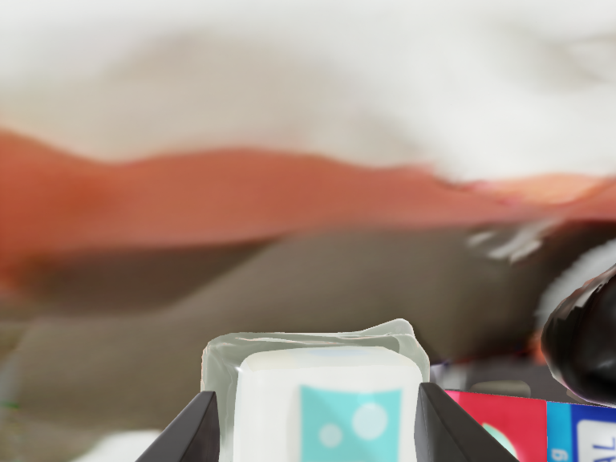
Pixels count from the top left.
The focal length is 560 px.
Report the depth value at the surface at <428, 416>. [inches]
Answer:
3.9 inches
what is distance between the surface at <598, 370> and the surface at <566, 437>
[inches]
Answer:
1.4 inches
Which one is closer to the lens, the surface at <588, 301> or the surface at <470, 412>, in this image?
Answer:
The surface at <588, 301>
